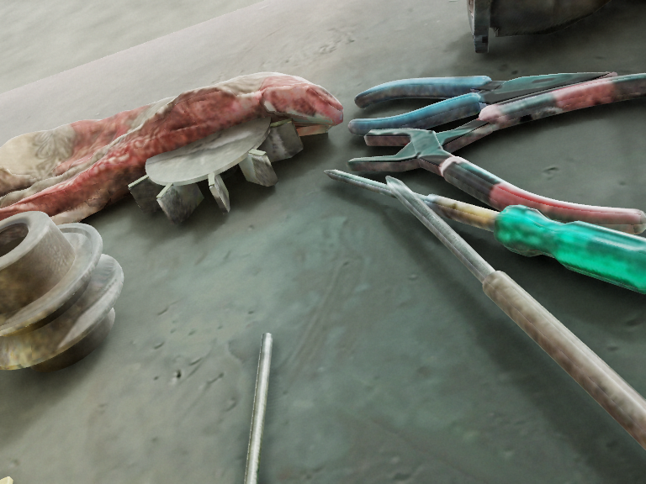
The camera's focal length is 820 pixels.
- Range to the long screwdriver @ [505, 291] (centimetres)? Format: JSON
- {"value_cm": 34.1}
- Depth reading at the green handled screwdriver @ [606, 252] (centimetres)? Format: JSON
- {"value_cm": 33.5}
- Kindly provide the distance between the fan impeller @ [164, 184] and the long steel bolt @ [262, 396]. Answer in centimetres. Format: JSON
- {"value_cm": 20.0}
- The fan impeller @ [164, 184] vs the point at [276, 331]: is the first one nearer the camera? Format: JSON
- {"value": false}
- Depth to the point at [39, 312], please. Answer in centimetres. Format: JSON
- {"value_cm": 40.7}
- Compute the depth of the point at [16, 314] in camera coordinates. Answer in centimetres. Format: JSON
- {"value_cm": 41.6}
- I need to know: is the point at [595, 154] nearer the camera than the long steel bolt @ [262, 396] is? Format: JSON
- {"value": false}
